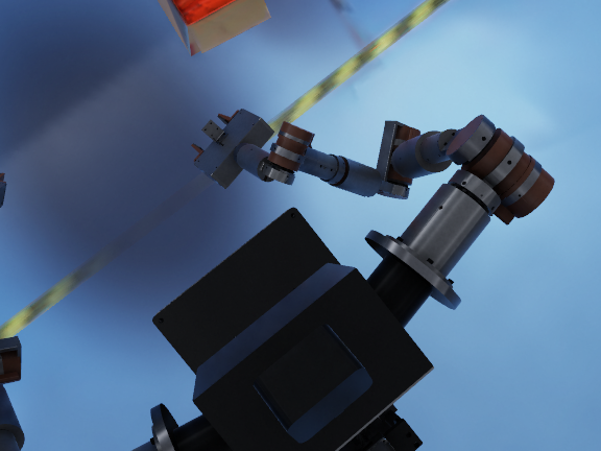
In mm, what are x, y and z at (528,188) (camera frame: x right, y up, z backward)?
(344, 56, -1123)

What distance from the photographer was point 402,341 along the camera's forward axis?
1.042 metres

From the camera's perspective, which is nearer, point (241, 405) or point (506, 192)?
point (241, 405)

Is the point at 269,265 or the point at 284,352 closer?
the point at 284,352

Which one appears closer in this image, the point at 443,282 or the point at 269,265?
the point at 443,282

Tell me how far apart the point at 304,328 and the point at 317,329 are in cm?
18.5

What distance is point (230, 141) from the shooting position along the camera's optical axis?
1419 millimetres

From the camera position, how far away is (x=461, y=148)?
3.674ft

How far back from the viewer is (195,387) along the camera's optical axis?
109.5cm

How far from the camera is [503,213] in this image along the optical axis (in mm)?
1159

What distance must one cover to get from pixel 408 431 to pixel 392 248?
30.0cm

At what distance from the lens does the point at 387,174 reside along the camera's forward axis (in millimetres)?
1469

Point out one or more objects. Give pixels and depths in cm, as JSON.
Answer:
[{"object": "cardboard box", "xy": [230, 24], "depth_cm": 200.8}]

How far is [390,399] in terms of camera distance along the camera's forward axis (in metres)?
1.038

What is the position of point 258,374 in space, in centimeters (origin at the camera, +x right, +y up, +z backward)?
(-5.7, -20.1, -101.9)

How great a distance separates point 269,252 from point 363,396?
0.955 m

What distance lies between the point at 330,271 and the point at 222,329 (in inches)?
32.42

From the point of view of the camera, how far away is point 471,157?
112.2 cm
